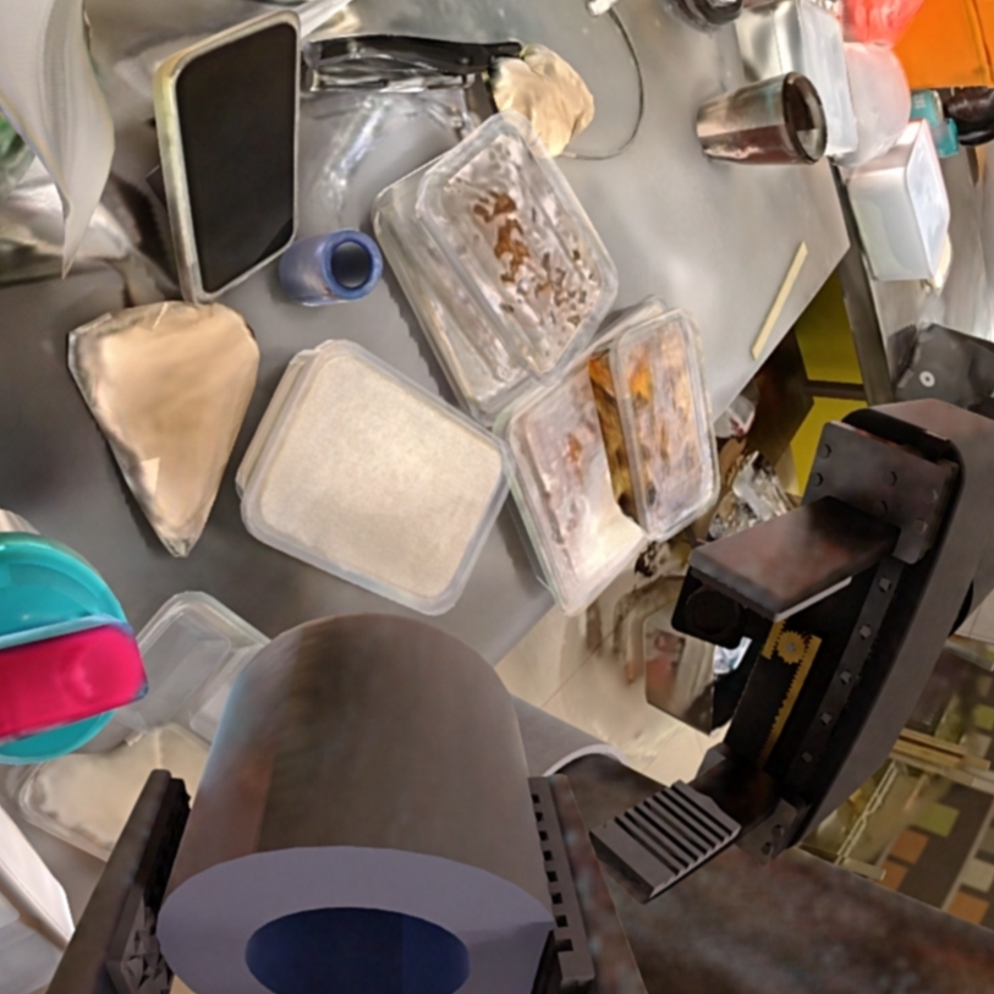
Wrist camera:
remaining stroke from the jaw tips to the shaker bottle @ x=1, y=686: 0.10m.
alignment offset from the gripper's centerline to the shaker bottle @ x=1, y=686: 0.13m left, 0.05m down.
